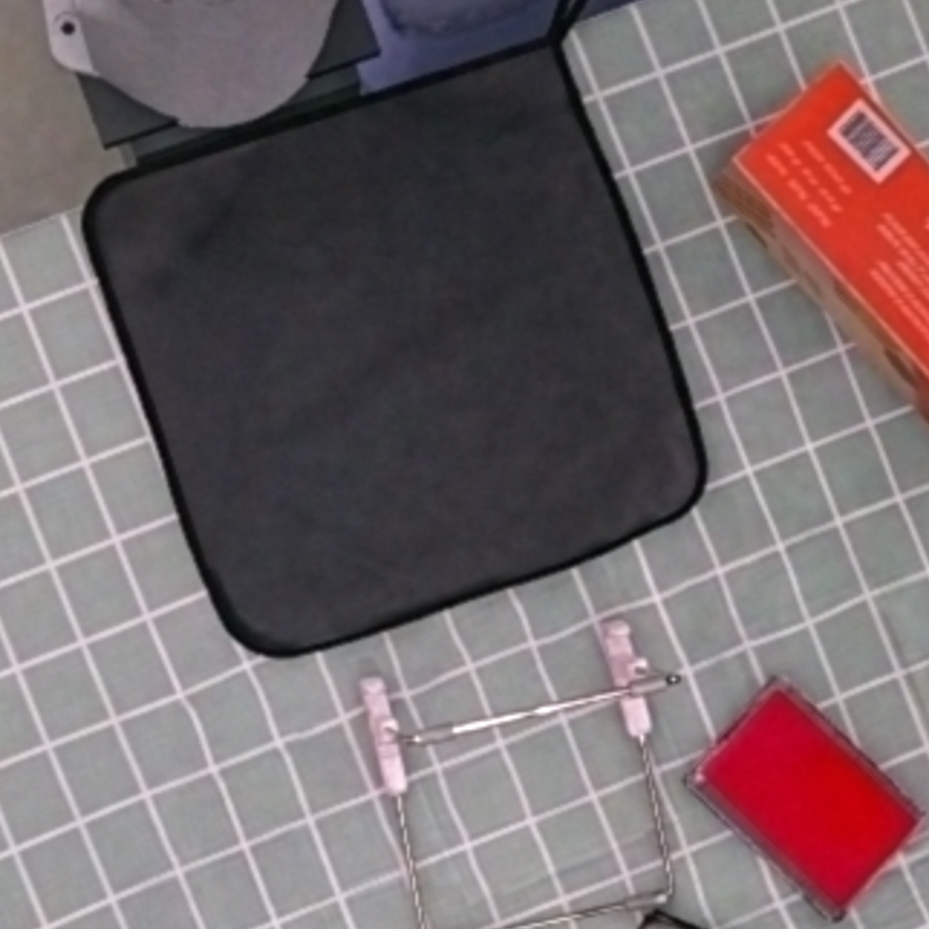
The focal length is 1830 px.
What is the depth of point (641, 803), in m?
1.057
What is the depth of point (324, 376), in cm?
105.2
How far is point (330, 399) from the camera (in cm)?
105.0
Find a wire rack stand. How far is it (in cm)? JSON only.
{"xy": [390, 768], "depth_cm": 103.7}
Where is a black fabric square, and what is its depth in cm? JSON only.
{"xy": [503, 364], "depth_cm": 105.4}
